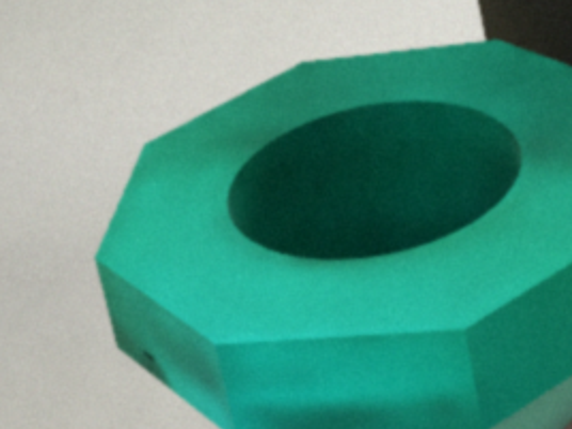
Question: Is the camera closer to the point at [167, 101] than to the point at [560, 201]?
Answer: No.

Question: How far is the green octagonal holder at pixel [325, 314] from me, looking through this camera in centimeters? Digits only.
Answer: 33.7

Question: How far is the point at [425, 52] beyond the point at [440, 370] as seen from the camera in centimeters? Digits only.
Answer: 9.8

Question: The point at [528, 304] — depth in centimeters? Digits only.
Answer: 33.2

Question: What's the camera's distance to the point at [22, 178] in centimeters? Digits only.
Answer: 86.9

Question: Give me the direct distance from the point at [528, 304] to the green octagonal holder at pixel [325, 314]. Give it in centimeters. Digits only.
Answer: 4.1

